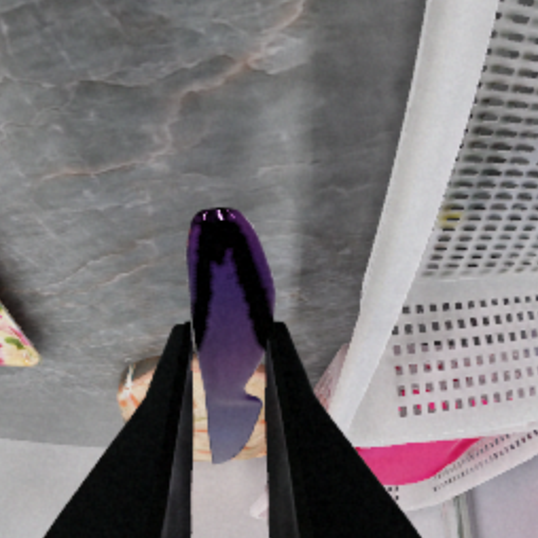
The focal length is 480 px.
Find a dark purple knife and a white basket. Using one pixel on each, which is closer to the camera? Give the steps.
Dark purple knife: at (214, 240), depth ≈ 8.8 cm
White basket: at (371, 403), depth ≈ 29.2 cm
Compare the depths: 8.8 < 29.2
Closer to the camera: dark purple knife
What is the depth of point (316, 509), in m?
0.076
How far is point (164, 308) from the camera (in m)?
0.361
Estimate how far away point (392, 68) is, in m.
0.203
